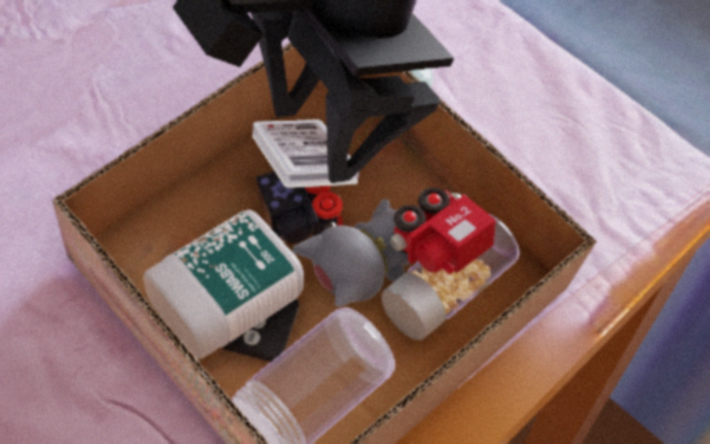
A grasp on the red toy train car at 448,247 requires a jaw opening of about 54 mm.
The estimated depth of the white green swab container at 222,265 from the camera is 712 mm.
The real width of the white green swab container at 222,265 is roughly 60 mm.
The camera is separated from the clear plastic jar at 337,368 by 678 mm.
The red toy train car at 448,247 lies at a distance from the clear bottle at 458,292 of about 34 mm.
